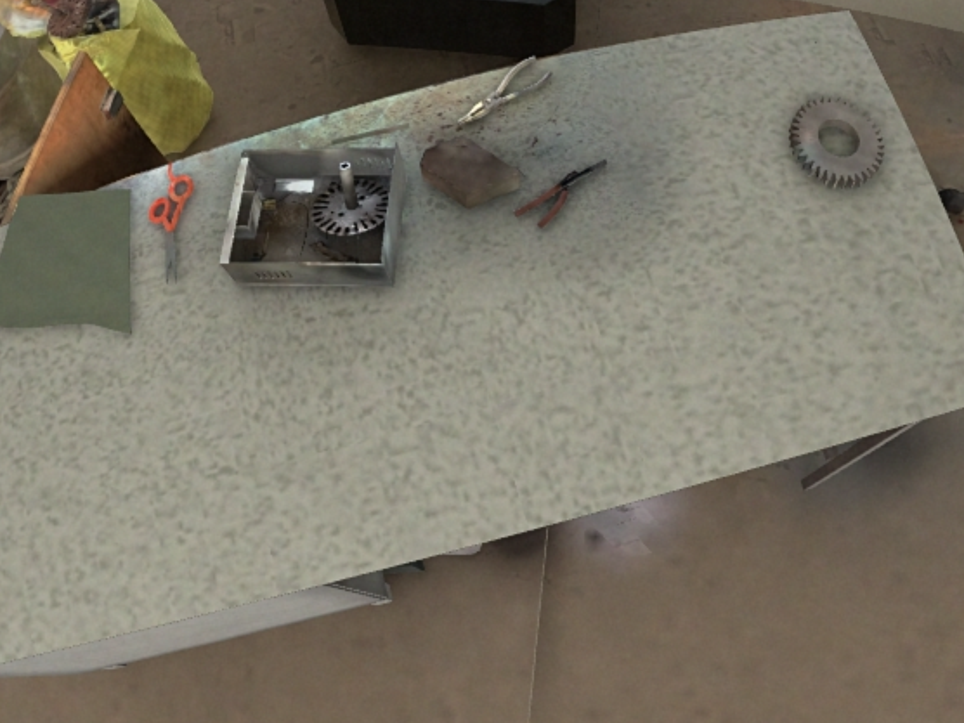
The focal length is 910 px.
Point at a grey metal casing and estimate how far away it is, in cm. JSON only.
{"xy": [247, 247], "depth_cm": 111.3}
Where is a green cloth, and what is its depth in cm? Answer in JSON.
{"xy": [49, 285], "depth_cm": 110.1}
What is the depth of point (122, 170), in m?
1.449
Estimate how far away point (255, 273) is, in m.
1.065
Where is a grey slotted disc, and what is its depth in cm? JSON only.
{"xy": [349, 195], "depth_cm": 106.7}
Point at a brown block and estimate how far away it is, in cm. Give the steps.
Location: (446, 174)
Endpoints: (428, 147), (502, 195)
Apparent size = sqrt((502 - 428)^2 + (195 - 147)^2) = 88 px
True size ≈ 11.4 cm
Depth = focal length * true size / apparent size = 910 * 11.4 / 88 = 117.9 cm
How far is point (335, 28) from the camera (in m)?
2.015
